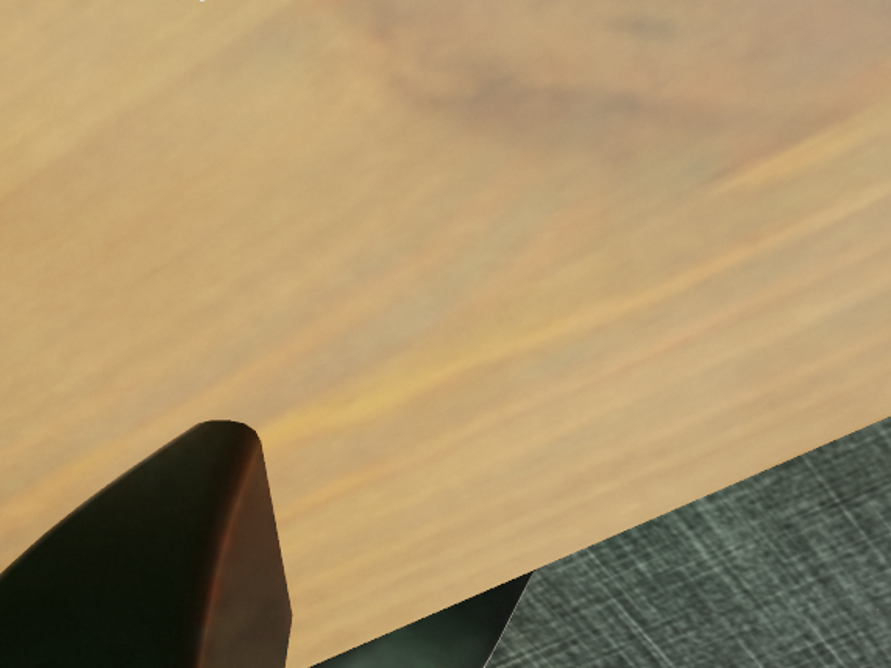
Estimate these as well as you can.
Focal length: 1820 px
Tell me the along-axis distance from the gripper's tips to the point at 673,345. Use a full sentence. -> Depth-wise, along the approach, the point at 673,345 lies in front of the fingers by 12.1 cm.
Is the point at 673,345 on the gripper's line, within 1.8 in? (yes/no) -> no
